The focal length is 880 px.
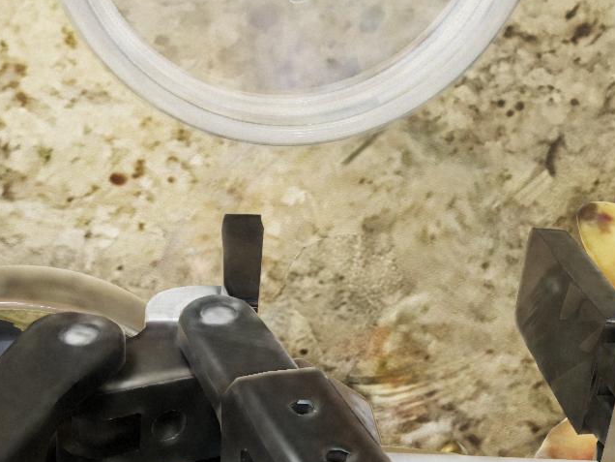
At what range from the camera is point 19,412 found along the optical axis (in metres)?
0.101

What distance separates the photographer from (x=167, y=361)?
0.124m

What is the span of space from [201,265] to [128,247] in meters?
0.034

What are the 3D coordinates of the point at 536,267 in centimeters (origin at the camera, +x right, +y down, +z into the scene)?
(4.3, 0.7, 16.7)

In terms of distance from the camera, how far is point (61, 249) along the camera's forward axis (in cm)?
37.8

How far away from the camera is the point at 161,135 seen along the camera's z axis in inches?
14.04

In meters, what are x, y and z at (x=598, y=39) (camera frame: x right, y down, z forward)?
(0.119, -0.078, 0.361)

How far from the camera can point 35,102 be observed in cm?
34.2

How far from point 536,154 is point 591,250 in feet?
0.159

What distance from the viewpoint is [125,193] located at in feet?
1.208

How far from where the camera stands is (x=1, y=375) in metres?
0.108

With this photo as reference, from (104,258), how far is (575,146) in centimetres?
21.2

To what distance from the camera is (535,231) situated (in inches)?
6.65

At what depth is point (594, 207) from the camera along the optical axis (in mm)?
384

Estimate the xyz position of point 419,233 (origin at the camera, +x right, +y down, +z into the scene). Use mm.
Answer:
(50, 1, 399)
